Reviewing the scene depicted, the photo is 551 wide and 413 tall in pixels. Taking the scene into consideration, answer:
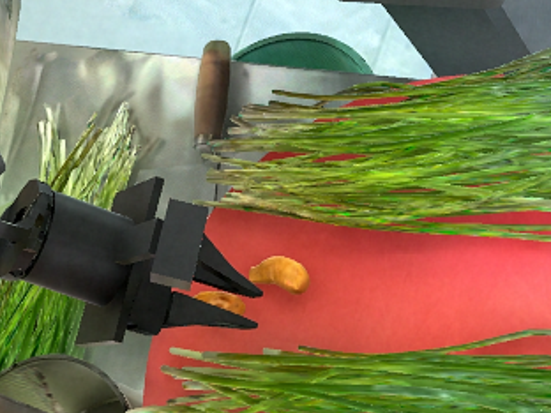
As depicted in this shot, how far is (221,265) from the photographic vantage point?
0.693 metres

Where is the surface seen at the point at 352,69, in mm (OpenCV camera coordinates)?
(114, -205, 1690)

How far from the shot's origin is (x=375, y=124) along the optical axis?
78.8 cm

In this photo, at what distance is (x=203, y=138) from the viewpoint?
100.6 cm

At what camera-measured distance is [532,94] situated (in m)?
0.727

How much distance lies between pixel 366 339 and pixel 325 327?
3.1cm

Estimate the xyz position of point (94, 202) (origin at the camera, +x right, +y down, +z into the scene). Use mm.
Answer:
(-172, -4, 1055)

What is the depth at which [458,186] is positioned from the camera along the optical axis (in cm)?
73.0

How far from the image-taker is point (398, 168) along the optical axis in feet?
2.463

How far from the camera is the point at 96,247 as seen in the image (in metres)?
0.646

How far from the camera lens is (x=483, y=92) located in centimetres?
75.4
